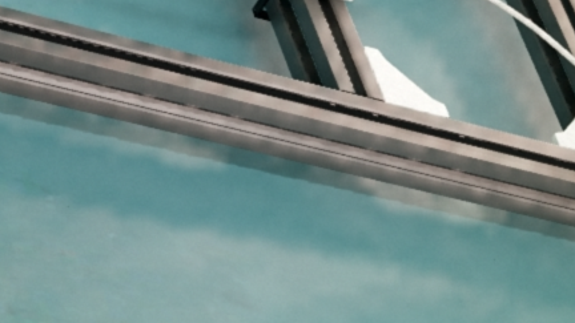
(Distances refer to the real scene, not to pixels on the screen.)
Query: Work out how far the point at column 402, row 274 is from the point at column 64, row 141. Round it.
Result: around 13 cm
Query: Depth to the point at column 141, row 0, please. Round it.
Result: around 120 cm
Query: Distance of the point at column 64, row 141 from the lens? Round it.
Result: around 111 cm
Query: please estimate depth for the point at column 399, row 270
Round it.
Result: around 116 cm
Query: Quick one: depth of the point at column 402, row 274? Round it.
Result: around 116 cm
Query: How far does the point at column 406, row 67 lie from the point of view of this shot? Round it.
Result: around 127 cm
Query: Estimate depth: the point at column 399, row 267. Round it.
Result: around 116 cm
